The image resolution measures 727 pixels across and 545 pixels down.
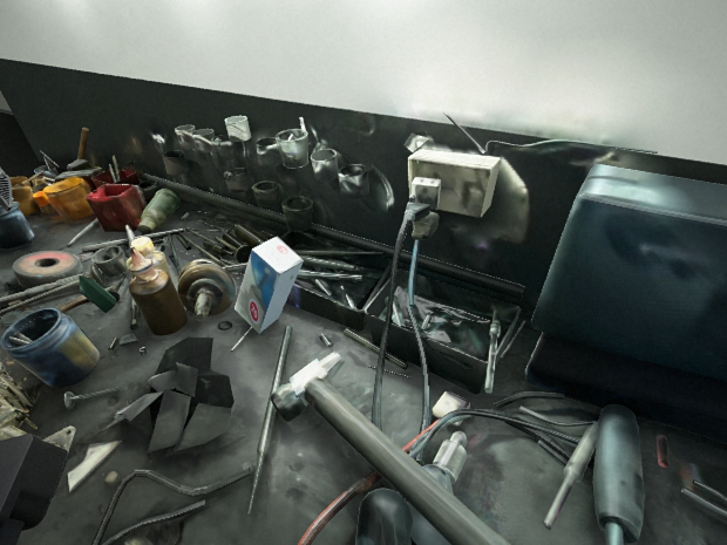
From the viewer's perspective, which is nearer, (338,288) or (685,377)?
(685,377)

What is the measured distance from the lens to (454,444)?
1.363 ft

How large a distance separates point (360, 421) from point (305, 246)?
0.404 metres

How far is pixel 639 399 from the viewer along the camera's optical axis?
1.448ft

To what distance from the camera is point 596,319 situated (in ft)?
1.564

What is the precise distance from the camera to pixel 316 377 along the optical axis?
1.591ft

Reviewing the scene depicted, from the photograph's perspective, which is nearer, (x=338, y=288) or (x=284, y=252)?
(x=284, y=252)

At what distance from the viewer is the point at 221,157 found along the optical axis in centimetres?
76.0

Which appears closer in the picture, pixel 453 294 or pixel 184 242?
pixel 453 294

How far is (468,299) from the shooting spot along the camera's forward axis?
22.82 inches

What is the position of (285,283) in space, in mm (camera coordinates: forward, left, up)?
(560, 110, -15)

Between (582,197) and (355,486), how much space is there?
376 mm

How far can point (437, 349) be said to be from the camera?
0.514 metres

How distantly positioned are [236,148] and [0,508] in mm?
672

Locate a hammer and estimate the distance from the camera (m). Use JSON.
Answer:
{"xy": [414, 477], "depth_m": 0.362}

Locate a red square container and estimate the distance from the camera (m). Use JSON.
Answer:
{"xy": [114, 213], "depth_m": 0.857}

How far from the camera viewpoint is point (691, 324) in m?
0.418

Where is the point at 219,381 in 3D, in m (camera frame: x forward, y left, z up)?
(0.519, 0.187, -0.142)

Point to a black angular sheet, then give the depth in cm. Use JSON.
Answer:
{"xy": [189, 397], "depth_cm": 48.5}

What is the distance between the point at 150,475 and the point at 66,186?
32.36 inches
